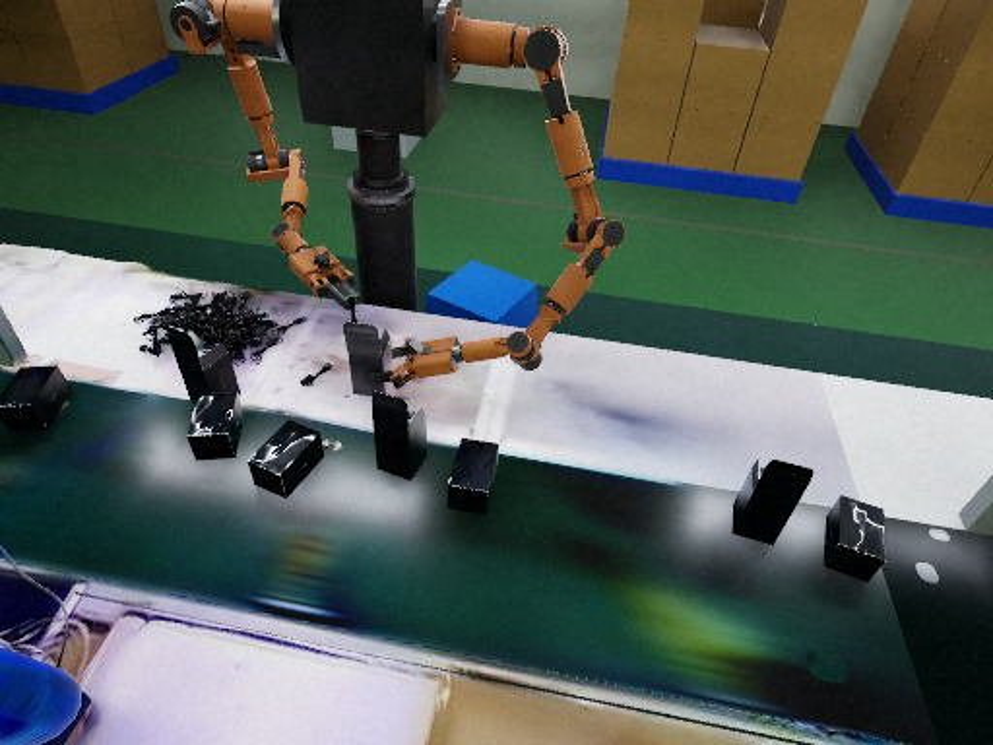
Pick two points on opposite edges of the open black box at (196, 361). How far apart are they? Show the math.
Actual size ≈ 10.2 cm
Edges: (178, 369), (226, 350)
Size in the image = √((226 - 178)² + (369 - 350)²) = 52 px
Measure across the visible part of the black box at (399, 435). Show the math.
Actual size ≈ 9.5 cm
Edges: (374, 435), (426, 435)
Size in the image = 426 - 374 = 52 px
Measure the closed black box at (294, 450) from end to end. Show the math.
Actual size ≈ 13.9 cm
Edges: (259, 486), (315, 430)
Size in the image = √((315 - 259)² + (486 - 430)²) = 79 px
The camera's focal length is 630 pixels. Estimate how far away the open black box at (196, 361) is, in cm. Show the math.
Depth = focal length × actual size / size in the image = 630 × 10.2 / 52 = 123.6 cm
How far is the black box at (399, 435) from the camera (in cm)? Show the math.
Depth = focal length × actual size / size in the image = 630 × 9.5 / 52 = 115.1 cm
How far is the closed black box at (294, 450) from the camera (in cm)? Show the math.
Depth = focal length × actual size / size in the image = 630 × 13.9 / 79 = 110.8 cm
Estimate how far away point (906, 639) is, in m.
1.008
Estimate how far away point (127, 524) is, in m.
1.088
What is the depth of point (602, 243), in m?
1.300
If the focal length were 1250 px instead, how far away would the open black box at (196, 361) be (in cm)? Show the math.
Depth = focal length × actual size / size in the image = 1250 × 10.2 / 52 = 245.2 cm
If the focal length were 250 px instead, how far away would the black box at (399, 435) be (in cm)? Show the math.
Depth = focal length × actual size / size in the image = 250 × 9.5 / 52 = 45.7 cm
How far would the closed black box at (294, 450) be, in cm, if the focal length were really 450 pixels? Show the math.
Depth = focal length × actual size / size in the image = 450 × 13.9 / 79 = 79.2 cm
